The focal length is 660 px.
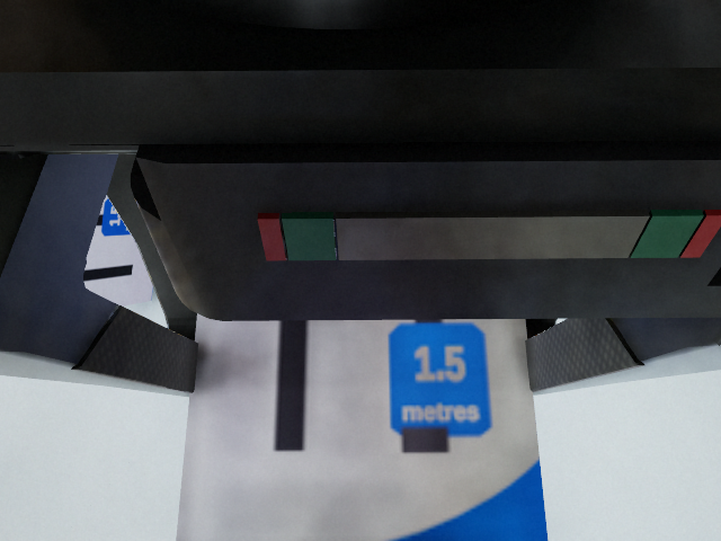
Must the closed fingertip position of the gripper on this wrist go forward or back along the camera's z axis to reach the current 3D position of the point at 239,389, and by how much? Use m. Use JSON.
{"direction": "forward", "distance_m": 0.023}

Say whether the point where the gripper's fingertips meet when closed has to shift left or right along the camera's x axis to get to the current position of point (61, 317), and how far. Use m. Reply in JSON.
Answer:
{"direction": "left", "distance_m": 0.034}

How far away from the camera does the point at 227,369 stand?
121 millimetres

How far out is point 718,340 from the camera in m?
0.06

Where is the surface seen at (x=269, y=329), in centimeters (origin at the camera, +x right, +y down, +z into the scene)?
(-1.7, 1.1, 12.4)

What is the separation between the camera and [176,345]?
0.11m

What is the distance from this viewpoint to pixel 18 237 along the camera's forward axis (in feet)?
0.22

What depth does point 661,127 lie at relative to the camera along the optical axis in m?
0.04

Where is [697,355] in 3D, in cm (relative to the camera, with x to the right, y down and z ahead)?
(3.6, 0.9, 6.9)

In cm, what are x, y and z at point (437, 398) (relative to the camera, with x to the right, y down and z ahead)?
(1.4, 2.3, 11.8)

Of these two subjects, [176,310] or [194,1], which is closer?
[194,1]

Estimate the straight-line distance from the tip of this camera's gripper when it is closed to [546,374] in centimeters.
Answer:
4.3

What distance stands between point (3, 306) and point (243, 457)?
61mm

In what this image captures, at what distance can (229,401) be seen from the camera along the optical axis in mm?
119

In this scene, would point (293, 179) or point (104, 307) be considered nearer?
point (293, 179)

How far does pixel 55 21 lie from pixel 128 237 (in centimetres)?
29.2

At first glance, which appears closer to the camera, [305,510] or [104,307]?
[104,307]

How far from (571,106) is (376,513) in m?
0.09

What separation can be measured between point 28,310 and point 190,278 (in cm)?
2.5

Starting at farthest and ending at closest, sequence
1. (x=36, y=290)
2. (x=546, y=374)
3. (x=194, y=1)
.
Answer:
(x=546, y=374) > (x=36, y=290) > (x=194, y=1)

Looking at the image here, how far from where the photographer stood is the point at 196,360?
0.12 m

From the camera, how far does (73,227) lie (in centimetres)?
7.8

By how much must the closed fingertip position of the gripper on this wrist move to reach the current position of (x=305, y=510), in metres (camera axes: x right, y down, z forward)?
(-0.009, -0.004, 0.015)

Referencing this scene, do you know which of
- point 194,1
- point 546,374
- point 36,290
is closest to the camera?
point 194,1

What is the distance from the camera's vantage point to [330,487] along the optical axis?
0.11 m

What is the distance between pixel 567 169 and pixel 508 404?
0.269 ft

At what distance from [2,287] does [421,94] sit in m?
0.05
